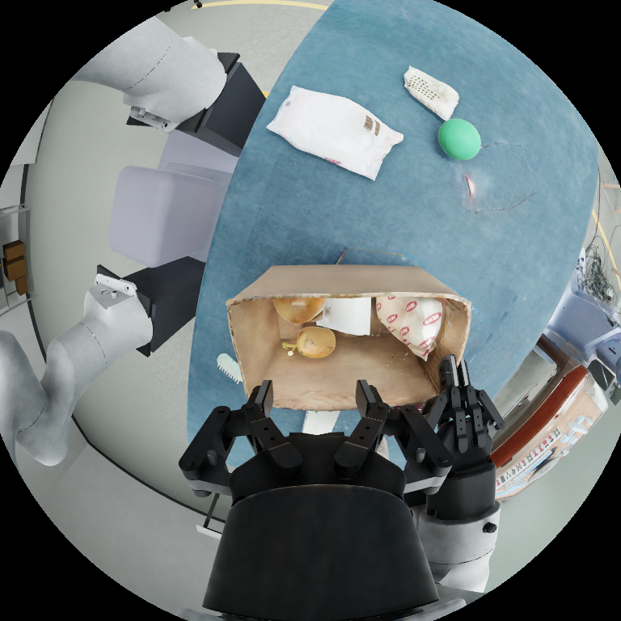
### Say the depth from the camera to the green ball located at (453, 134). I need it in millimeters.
The camera is 197 mm from the green ball located at (453, 134).

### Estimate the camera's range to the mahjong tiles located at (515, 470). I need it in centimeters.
Estimated at 55.7 cm.

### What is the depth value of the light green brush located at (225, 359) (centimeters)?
The camera is 42.8 cm from the light green brush located at (225, 359).

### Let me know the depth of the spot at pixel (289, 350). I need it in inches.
14.1 in or so.

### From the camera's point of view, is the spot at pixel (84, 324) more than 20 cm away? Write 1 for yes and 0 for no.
1

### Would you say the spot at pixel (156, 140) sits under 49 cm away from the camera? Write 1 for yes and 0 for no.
0

